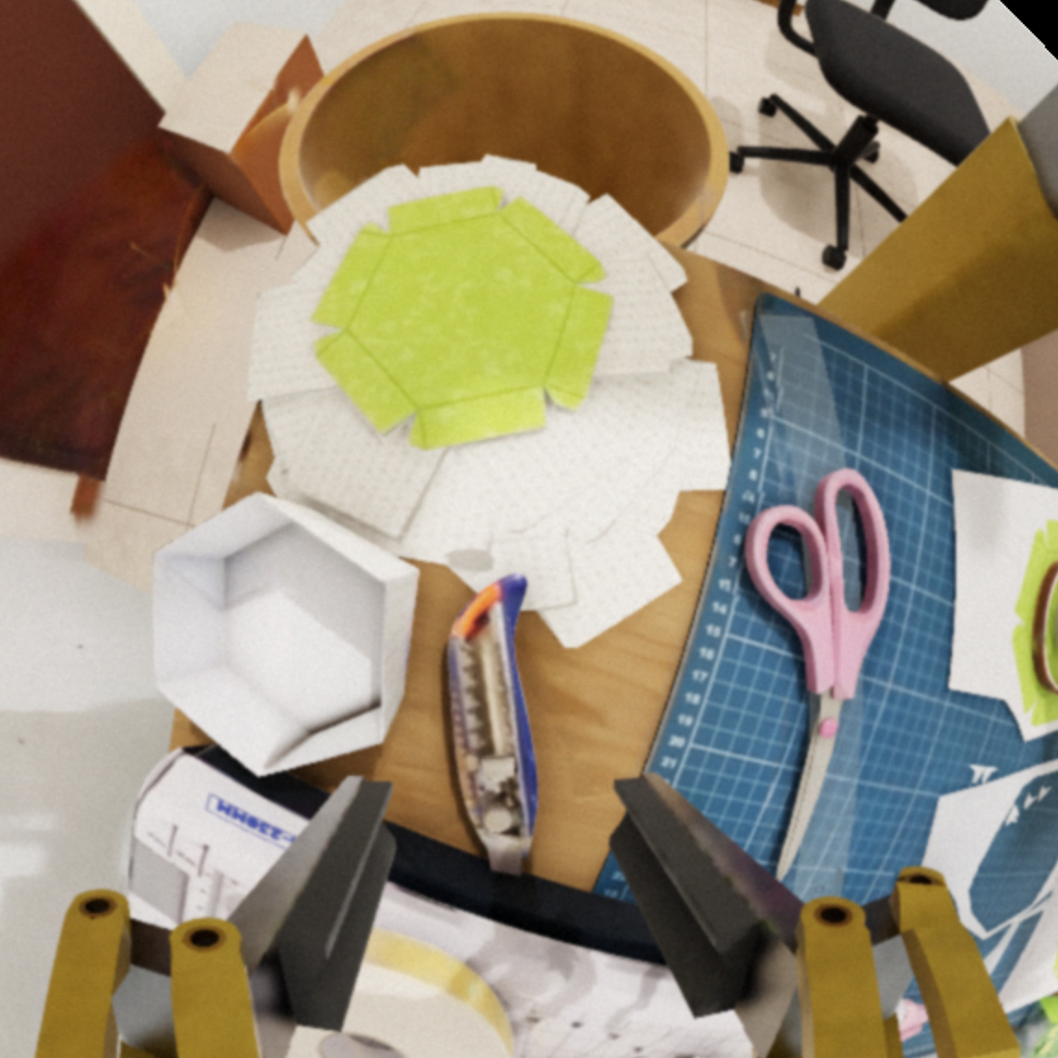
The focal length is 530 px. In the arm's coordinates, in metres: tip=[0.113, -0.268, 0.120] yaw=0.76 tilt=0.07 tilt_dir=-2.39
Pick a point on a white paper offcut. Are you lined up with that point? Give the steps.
White paper offcut: at (964, 847)
Where the gripper would land: (507, 737)
Gap right in the picture ≈ 0.281 m
Gap up in the picture ≈ -0.103 m
Picture right, in the arm's axes = (cos(yaw), sin(yaw)) = (cos(0.76), sin(0.76)) = (0.725, 0.689)
Picture up, in the arm's axes = (-sin(yaw), cos(yaw)) = (-0.689, 0.725)
Move = gap right × picture right + gap up × picture up = 0.281 × (0.725, 0.689) + (-0.103) × (-0.689, 0.725) = (0.275, 0.119) m
Target = tip + move = (0.113, -0.268) + (0.275, 0.119) = (0.388, -0.149) m
Length of the move = √(0.275² + 0.119²) = 0.300 m
Lined up (within 0.02 m)? 0.300 ≥ 0.02, so no
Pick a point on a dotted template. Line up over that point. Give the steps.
Dotted template: at (325, 425)
Where the gripper would land: (507, 737)
Gap right in the picture ≈ -0.081 m
Gap up in the picture ≈ 0.128 m
Picture right, in the arm's axes = (cos(yaw), sin(yaw)) = (cos(0.76), sin(0.76)) = (0.725, 0.689)
Picture up, in the arm's axes = (-sin(yaw), cos(yaw)) = (-0.689, 0.725)
Move = gap right × picture right + gap up × picture up = -0.081 × (0.725, 0.689) + 0.128 × (-0.689, 0.725) = (-0.147, 0.037) m
Target = tip + move = (0.113, -0.268) + (-0.147, 0.037) = (-0.034, -0.231) m
Length of the move = √((-0.147)² + 0.037²) = 0.152 m
Lined up to begin with (within 0.02 m)? 0.152 ≥ 0.02, so no
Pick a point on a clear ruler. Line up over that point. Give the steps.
Clear ruler: at (812, 424)
Where the gripper would land: (507, 737)
Gap right in the picture ≈ 0.140 m
Gap up in the picture ≈ 0.132 m
Picture right, in the arm's axes = (cos(yaw), sin(yaw)) = (cos(0.76), sin(0.76)) = (0.725, 0.689)
Picture up, in the arm's axes = (-sin(yaw), cos(yaw)) = (-0.689, 0.725)
Move = gap right × picture right + gap up × picture up = 0.140 × (0.725, 0.689) + 0.132 × (-0.689, 0.725) = (0.011, 0.192) m
Target = tip + move = (0.113, -0.268) + (0.011, 0.192) = (0.124, -0.076) m
Length of the move = √(0.011² + 0.192²) = 0.192 m
Lined up to begin with (within 0.02 m)? 0.192 ≥ 0.02, so no
